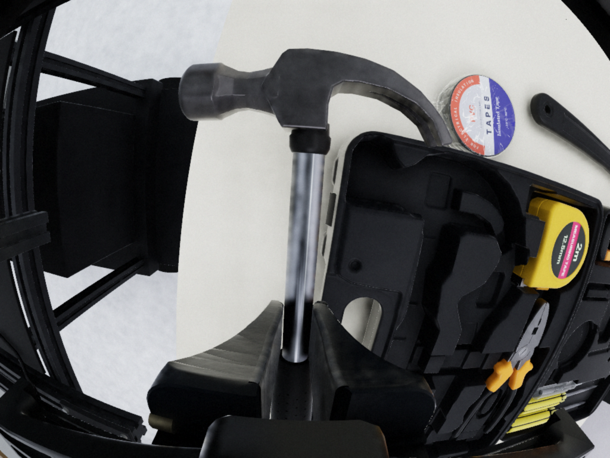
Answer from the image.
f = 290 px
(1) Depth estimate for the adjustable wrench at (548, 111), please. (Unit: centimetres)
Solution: about 14.0 centimetres
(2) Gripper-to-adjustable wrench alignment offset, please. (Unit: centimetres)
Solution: right: 17.8 centimetres, then up: 11.4 centimetres
